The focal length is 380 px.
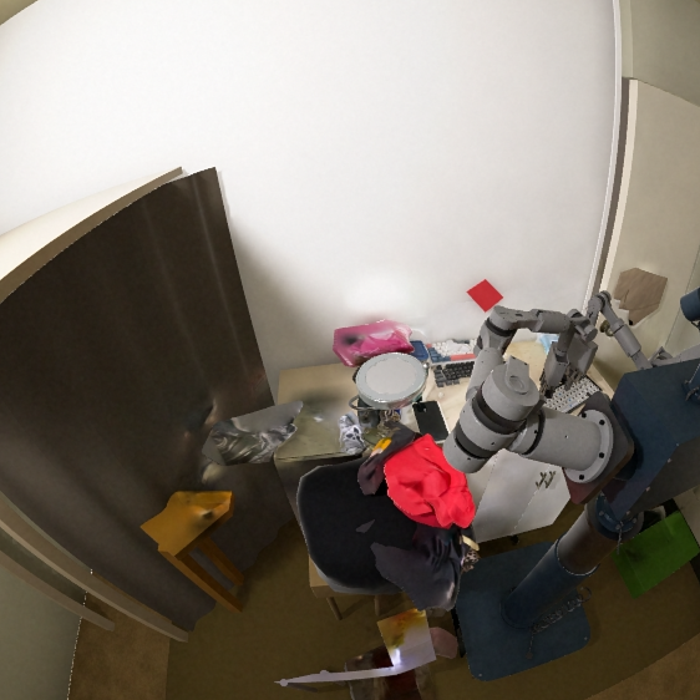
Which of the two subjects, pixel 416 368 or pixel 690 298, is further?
pixel 416 368

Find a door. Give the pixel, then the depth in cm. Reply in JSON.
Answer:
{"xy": [649, 182], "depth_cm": 98.3}

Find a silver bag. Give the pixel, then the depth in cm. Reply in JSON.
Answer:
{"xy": [224, 444], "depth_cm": 107.2}

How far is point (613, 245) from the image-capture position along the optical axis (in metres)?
1.16

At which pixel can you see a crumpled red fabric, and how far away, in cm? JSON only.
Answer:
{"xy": [431, 502], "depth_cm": 76.6}

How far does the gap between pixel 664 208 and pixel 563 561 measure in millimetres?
1339

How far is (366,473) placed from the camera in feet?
2.72

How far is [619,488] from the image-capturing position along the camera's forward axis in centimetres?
50.6

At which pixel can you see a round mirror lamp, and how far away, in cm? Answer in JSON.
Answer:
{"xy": [397, 381], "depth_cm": 90.5}

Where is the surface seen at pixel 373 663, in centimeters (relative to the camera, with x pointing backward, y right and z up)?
(-115.8, 10.0, -127.7)

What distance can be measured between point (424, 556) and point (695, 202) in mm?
1730

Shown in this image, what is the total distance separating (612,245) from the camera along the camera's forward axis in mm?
1163

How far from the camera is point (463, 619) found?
1135mm

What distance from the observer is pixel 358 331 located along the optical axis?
1.17 m

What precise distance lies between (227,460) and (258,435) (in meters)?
0.12

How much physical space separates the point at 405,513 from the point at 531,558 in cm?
95.9

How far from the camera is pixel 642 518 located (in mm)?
626

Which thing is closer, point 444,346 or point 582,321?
point 582,321

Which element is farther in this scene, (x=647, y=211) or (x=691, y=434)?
(x=647, y=211)

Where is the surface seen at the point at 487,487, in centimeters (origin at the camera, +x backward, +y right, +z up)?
(-126.2, 51.3, -50.4)

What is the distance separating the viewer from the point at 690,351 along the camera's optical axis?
718mm
